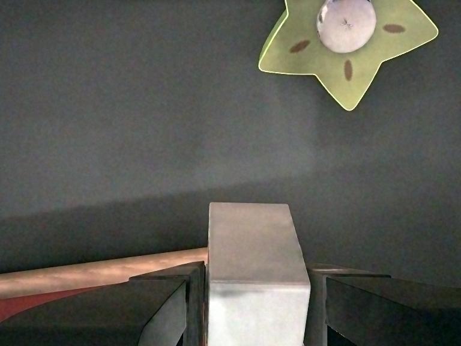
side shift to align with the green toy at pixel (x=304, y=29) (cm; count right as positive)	+1.7
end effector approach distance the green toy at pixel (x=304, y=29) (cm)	3.5
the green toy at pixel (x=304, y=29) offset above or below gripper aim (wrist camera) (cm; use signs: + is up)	+6.1
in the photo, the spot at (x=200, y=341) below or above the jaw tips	below
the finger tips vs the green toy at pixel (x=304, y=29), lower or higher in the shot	lower
